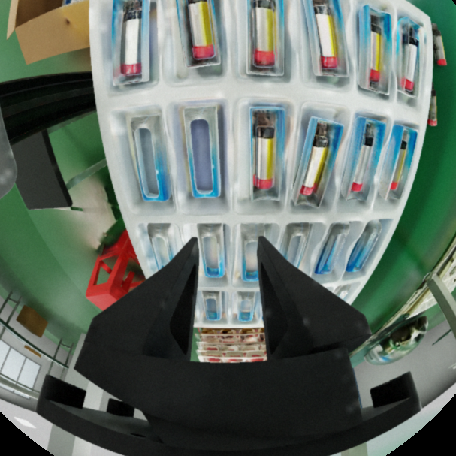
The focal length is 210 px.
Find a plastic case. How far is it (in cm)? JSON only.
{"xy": [198, 111], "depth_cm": 14.7}
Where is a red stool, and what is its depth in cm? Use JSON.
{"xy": [102, 293], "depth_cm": 95.5}
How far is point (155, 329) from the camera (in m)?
0.048
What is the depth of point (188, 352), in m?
0.083
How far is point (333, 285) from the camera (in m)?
0.243
